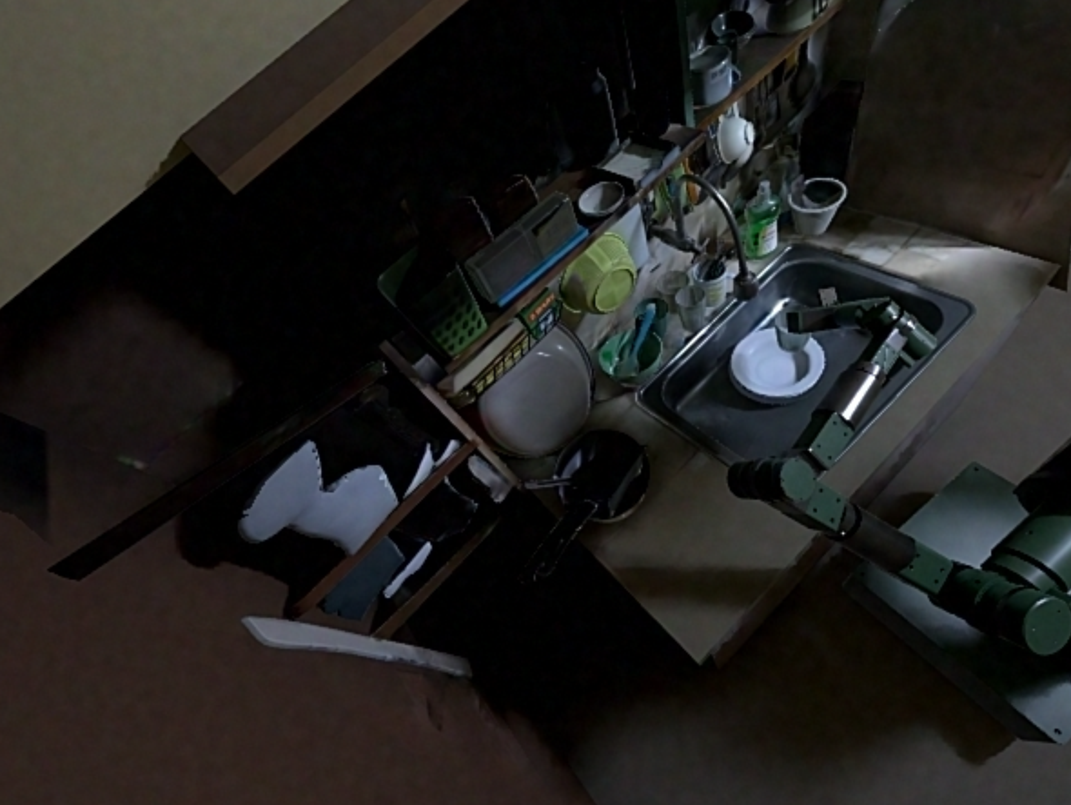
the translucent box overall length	19.9 centimeters.
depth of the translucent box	76.6 centimeters.
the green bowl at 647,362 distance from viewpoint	123.6 centimeters.
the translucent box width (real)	8.9 centimeters.
